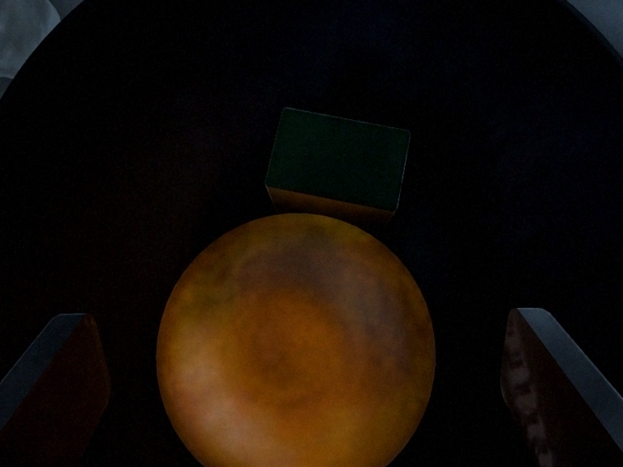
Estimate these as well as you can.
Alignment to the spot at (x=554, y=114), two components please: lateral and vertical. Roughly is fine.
Right 7 cm and up 3 cm.
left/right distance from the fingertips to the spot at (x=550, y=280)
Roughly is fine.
Right 7 cm.
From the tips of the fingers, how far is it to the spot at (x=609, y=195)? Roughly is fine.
9 cm.
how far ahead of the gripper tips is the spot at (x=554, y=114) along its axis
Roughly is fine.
5 cm.
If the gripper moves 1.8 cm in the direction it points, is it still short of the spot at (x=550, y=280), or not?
Yep.
